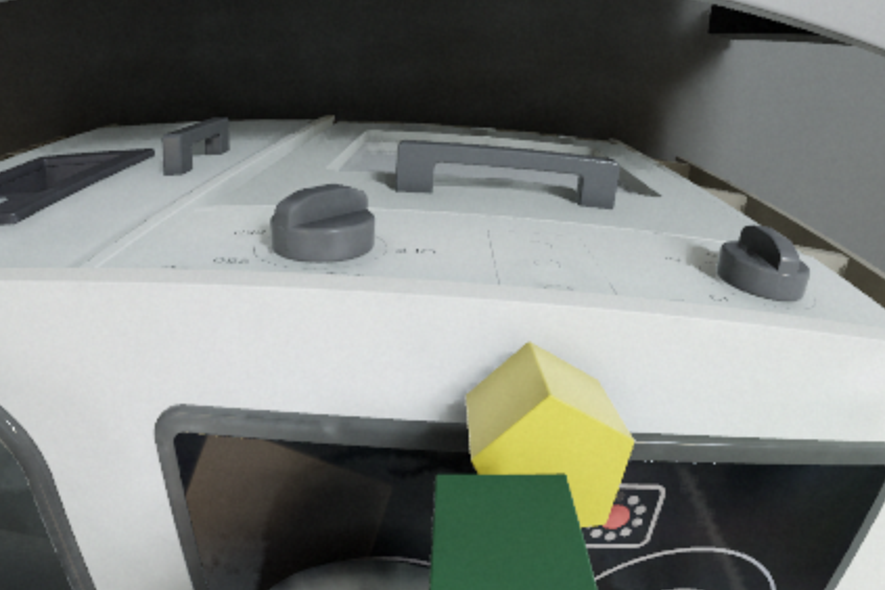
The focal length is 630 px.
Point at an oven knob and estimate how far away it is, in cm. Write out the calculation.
Pixel: (339, 218)
Edges: (269, 223), (373, 223)
Span in pixels = 373 - 269 = 104 px
Real span ≈ 3.7 cm
Distance = focal length · real span / span in pixels = 630 · 3.7 / 104 = 22.4 cm
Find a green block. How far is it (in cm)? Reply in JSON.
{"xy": [528, 570], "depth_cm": 9.6}
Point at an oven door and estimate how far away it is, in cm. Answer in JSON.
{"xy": [563, 191], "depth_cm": 35.6}
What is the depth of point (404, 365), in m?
0.181
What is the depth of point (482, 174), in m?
0.436
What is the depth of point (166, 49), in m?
0.598
